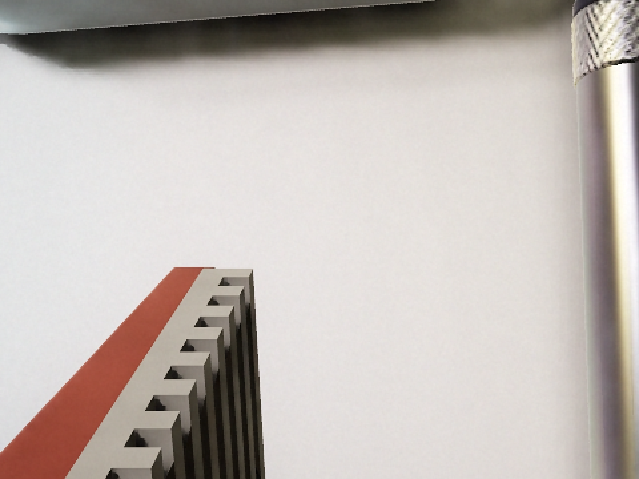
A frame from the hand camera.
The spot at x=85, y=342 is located 9.3 cm from the end effector's fingertips.
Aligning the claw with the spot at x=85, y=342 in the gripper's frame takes 5.9 cm to the left and 2.7 cm down.
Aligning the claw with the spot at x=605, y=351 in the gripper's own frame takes 2.1 cm to the right and 2.1 cm down.
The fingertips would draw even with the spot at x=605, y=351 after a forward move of 5.2 cm.
